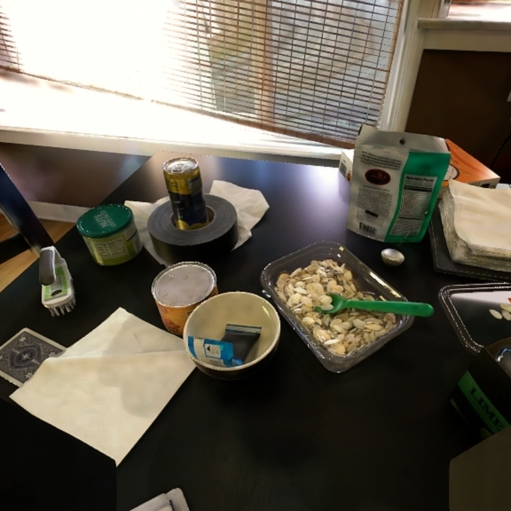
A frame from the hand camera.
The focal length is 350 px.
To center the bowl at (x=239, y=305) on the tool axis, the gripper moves 6.2 cm left and 2.3 cm down.
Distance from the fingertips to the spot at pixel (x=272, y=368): 38.0 cm.
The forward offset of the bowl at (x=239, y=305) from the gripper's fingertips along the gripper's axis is 38.6 cm.
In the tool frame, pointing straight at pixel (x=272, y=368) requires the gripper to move down.
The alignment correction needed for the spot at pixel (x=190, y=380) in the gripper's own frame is 11.9 cm left and 11.0 cm down.
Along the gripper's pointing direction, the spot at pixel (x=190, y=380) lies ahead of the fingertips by 35.3 cm.
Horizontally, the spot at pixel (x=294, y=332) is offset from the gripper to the right.
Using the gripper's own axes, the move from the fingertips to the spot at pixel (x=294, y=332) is 1.3 cm right, 6.4 cm down and 40.9 cm forward.
